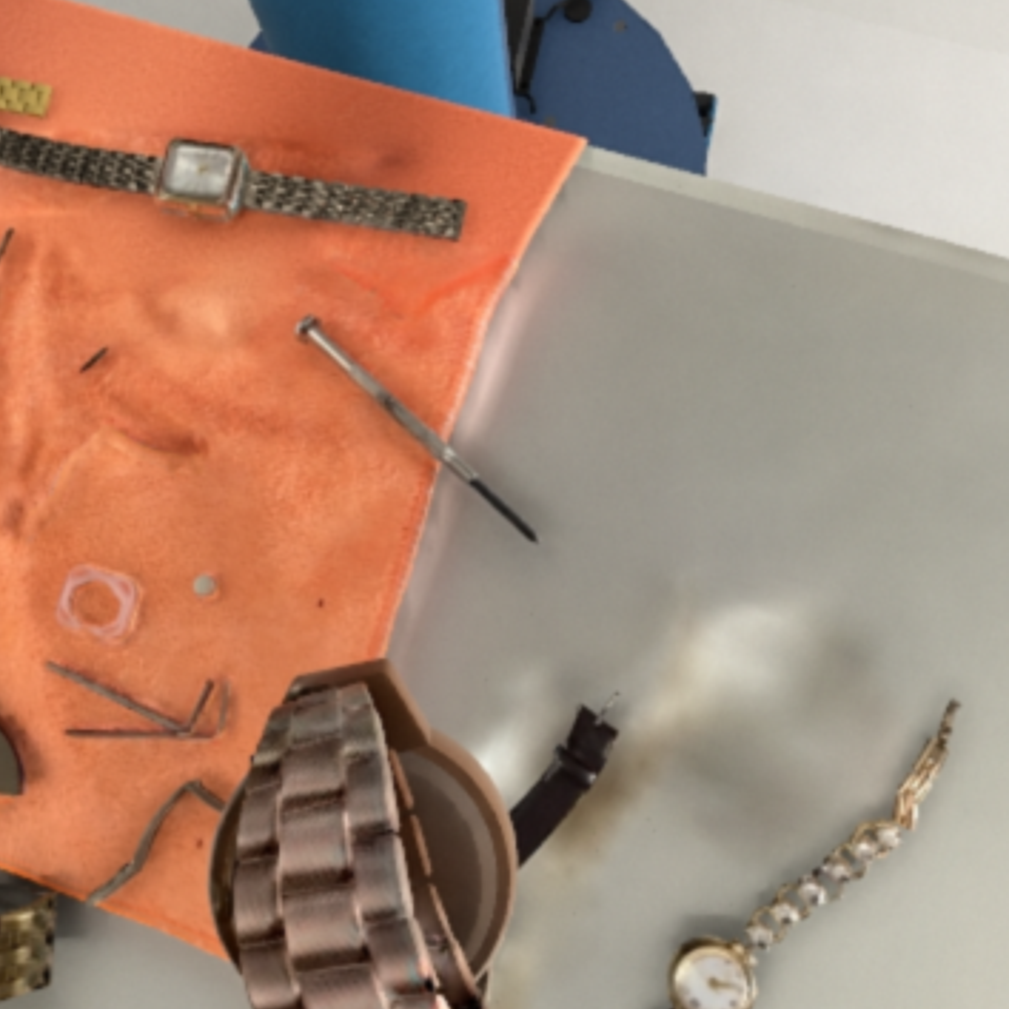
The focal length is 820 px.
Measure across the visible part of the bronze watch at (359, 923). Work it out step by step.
True size ≈ 3.7 cm
Opposite edges: (213, 923), (509, 923)
Apparent size = 509 - 213 = 296 px
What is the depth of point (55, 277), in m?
0.269
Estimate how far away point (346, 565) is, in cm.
24.8
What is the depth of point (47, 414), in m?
0.264
